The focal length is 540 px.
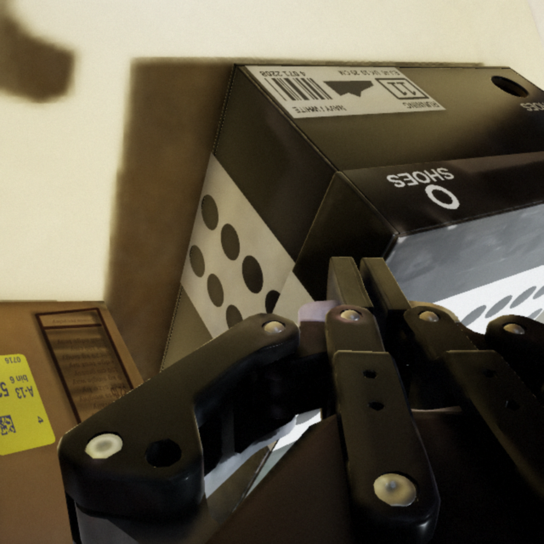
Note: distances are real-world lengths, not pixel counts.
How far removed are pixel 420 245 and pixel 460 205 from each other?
0.095 ft

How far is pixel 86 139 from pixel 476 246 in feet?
0.58

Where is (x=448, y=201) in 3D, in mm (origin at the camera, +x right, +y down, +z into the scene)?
(69, -28, 210)

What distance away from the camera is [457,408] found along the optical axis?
101 mm

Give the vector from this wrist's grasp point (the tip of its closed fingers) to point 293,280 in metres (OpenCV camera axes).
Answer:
(-0.017, -0.001, 0.064)

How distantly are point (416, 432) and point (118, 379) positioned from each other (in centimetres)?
23.2

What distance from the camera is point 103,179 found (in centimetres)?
26.3

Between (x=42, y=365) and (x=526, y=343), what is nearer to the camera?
(x=526, y=343)

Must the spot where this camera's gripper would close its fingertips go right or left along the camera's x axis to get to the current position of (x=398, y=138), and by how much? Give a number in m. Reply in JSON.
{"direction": "right", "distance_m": 0.031}

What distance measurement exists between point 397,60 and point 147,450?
285 millimetres

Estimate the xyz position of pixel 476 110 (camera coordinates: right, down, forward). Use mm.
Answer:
(112, -89, 296)

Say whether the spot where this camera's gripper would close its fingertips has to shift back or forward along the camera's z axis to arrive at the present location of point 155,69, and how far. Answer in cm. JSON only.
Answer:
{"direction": "forward", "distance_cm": 6.1}

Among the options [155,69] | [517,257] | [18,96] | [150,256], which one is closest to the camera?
[18,96]

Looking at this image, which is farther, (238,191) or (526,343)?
(238,191)

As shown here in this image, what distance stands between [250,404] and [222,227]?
17.1cm

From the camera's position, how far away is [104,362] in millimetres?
291

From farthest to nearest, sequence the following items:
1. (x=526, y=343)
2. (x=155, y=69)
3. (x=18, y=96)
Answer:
(x=155, y=69) → (x=18, y=96) → (x=526, y=343)

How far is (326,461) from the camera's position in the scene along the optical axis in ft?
0.28

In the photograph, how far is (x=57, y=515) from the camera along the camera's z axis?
0.22 metres

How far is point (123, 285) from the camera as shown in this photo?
1.074 ft

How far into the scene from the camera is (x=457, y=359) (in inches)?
4.03

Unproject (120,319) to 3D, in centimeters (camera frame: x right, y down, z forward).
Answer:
(-9.9, 3.1, 35.0)

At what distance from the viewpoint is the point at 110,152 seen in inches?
9.97

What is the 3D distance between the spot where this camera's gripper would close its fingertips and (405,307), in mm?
37

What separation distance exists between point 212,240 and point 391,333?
182 mm

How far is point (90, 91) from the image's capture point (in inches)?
8.91

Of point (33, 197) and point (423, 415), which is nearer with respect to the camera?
point (423, 415)
